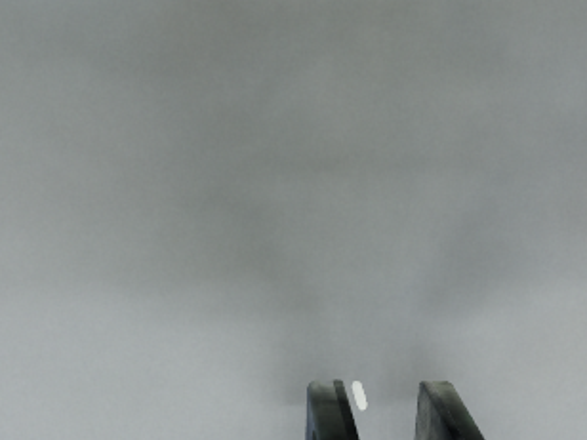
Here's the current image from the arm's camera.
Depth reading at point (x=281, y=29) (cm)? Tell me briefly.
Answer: Approximately 16.9 centimetres.
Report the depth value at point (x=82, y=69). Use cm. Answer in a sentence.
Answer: I'd say 16.8 centimetres.
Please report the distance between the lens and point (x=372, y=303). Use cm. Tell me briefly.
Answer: 18.0 centimetres from the camera.
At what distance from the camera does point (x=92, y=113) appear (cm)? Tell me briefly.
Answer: About 16.9 centimetres.
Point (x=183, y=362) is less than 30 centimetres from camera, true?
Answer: Yes
